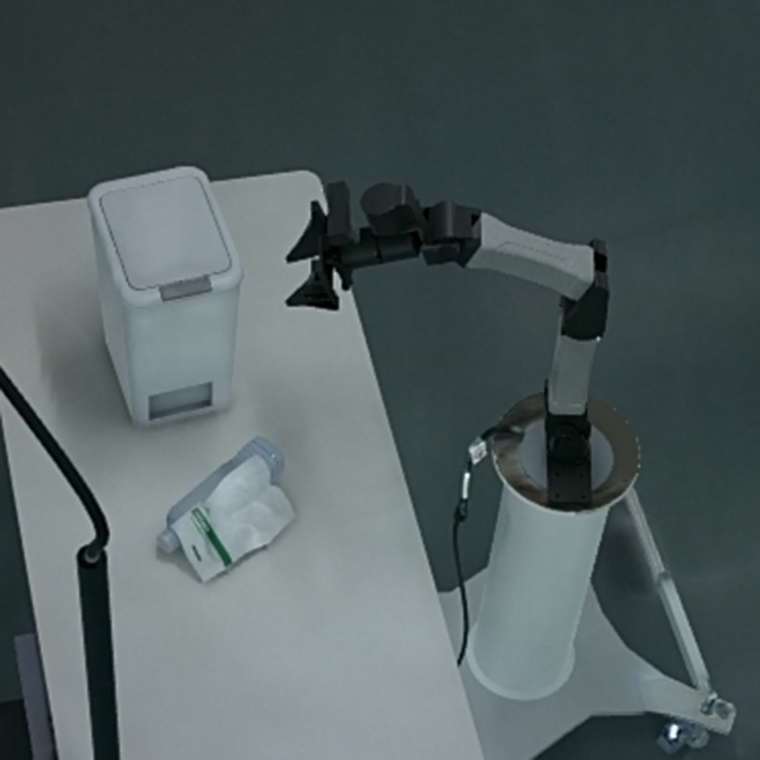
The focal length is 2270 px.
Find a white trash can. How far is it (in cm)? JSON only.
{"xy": [196, 259], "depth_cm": 334.3}
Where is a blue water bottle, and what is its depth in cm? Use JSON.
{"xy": [194, 496], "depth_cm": 346.1}
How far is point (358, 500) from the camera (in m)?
3.546
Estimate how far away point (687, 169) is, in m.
5.012
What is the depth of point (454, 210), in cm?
316.6
